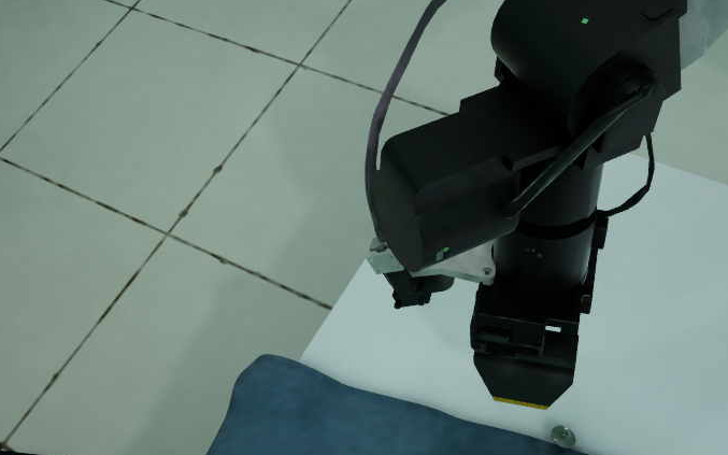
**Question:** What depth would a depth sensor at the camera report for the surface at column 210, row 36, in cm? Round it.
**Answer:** 145

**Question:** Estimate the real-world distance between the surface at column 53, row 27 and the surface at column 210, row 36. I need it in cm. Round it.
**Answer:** 28

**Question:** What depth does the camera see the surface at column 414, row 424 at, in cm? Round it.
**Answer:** 68

